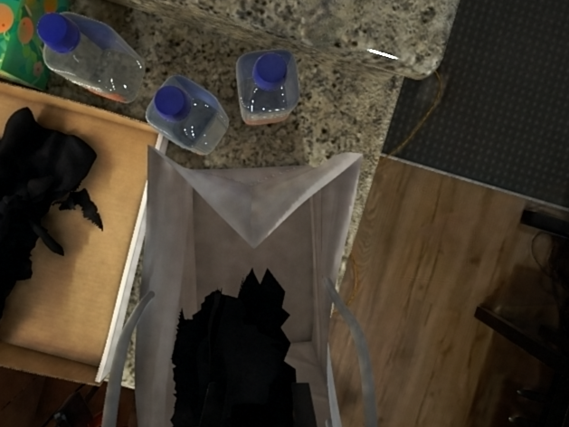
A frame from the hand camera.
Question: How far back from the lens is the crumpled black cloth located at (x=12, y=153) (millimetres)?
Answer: I'd estimate 483 millimetres.

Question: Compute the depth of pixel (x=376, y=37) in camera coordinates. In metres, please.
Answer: I'd estimate 0.423 metres.

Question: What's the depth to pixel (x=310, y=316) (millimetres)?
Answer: Close to 564 millimetres.

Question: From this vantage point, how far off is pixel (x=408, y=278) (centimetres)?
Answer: 146.6 centimetres or so.

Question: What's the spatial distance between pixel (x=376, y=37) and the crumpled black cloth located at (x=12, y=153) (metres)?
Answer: My estimate is 0.434 metres.

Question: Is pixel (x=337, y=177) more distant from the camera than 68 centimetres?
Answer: Nope

